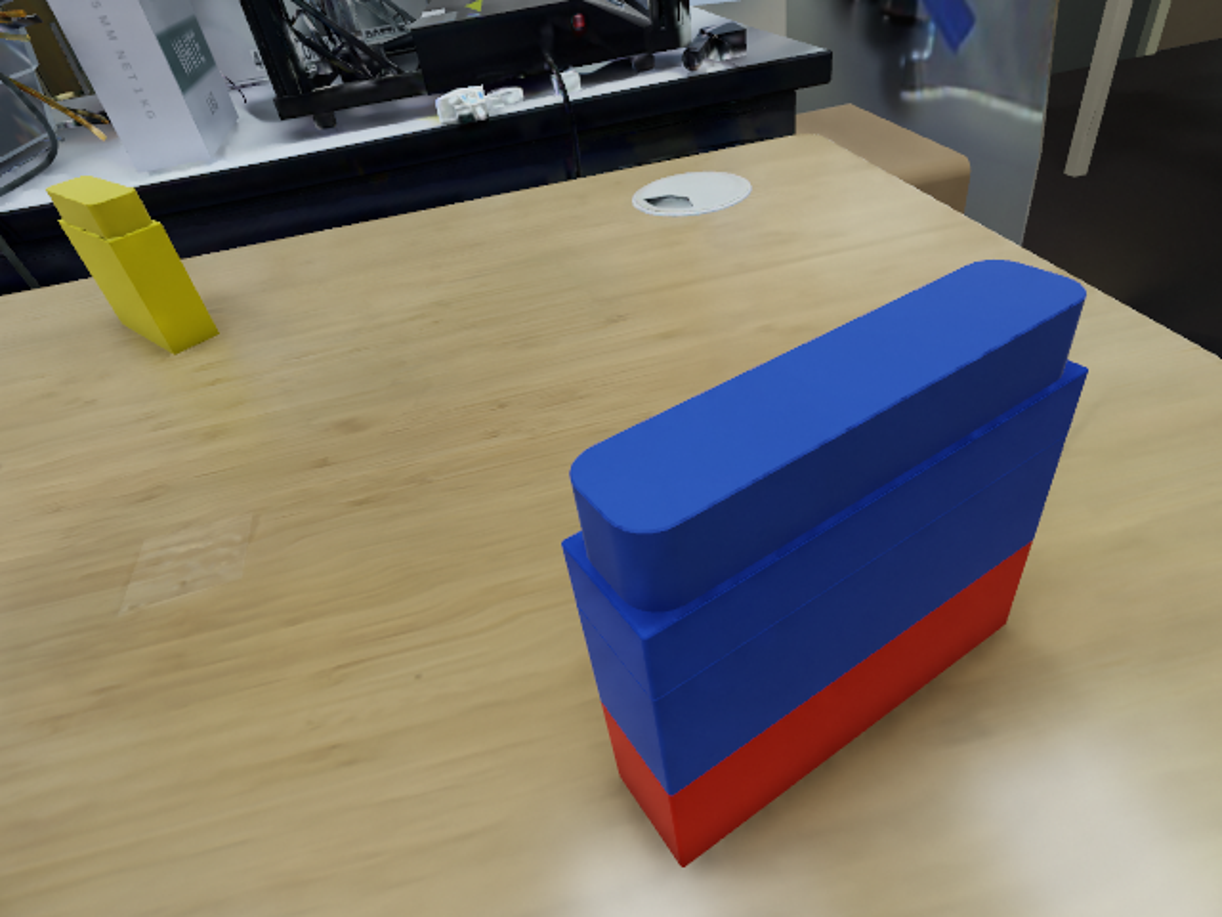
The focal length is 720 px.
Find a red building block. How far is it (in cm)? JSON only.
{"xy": [967, 612], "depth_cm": 20.3}
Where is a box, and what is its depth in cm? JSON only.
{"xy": [163, 98], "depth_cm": 68.1}
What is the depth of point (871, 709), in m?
0.200
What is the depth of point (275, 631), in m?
0.267
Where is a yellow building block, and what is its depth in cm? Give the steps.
Location: (147, 270)
Edges: (81, 176), (187, 349)
Span in pixels = √((187 − 81)² + (349 − 176)²) = 203 px
True span ≈ 12.8 cm
Depth = focal length × true span ÷ span in pixels = 720 × 12.8 ÷ 203 = 45.4 cm
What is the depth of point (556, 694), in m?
0.229
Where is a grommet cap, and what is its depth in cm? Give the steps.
Location: (715, 186)
Edges: (637, 191), (746, 191)
Span in pixels = 746 − 637 = 109 px
True span ≈ 8.9 cm
Depth = focal length × true span ÷ span in pixels = 720 × 8.9 ÷ 109 = 58.8 cm
